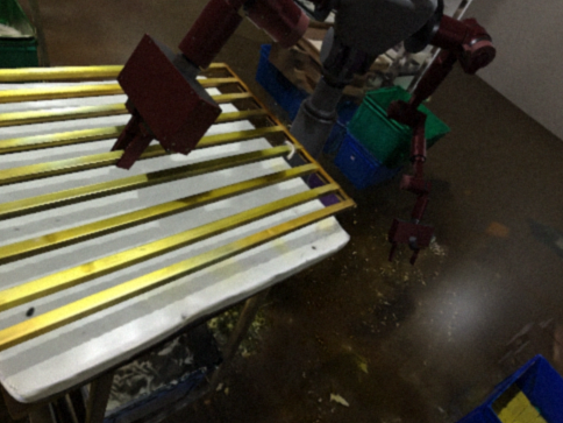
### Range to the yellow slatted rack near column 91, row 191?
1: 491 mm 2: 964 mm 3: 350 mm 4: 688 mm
1

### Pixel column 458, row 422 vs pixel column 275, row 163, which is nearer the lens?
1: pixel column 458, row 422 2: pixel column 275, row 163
2

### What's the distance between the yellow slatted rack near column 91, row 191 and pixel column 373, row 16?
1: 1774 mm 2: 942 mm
2

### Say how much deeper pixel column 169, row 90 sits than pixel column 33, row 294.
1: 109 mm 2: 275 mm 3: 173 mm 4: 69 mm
1

